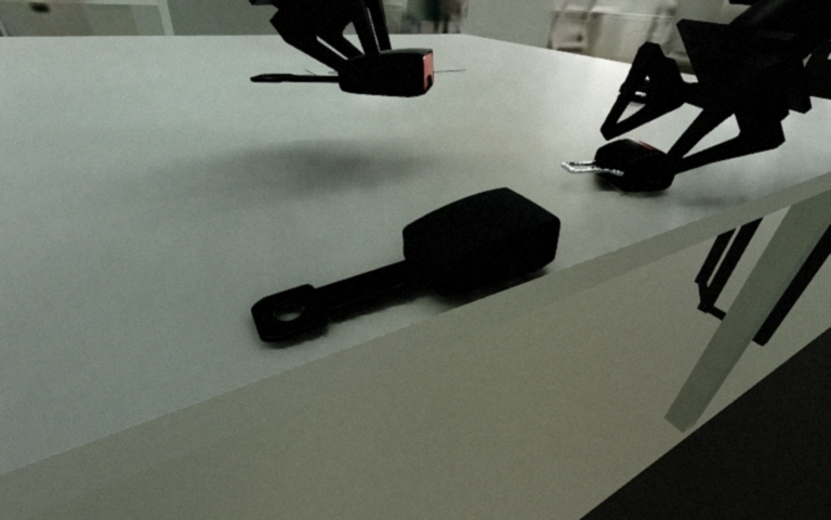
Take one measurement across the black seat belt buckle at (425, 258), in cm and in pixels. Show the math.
True span ~ 15.6 cm
Edge pixels: (252, 317), (556, 215)
Span in pixels = sqrt((556 - 252)**2 + (317 - 215)**2) = 321 px
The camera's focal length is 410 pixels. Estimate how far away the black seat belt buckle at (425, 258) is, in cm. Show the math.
Depth = focal length * true span / span in pixels = 410 * 15.6 / 321 = 19.9 cm
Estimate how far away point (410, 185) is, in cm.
32.7
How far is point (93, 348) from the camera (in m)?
0.17
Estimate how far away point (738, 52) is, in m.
0.29
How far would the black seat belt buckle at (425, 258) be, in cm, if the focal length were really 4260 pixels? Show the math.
Depth = focal length * true span / span in pixels = 4260 * 15.6 / 321 = 207.0 cm
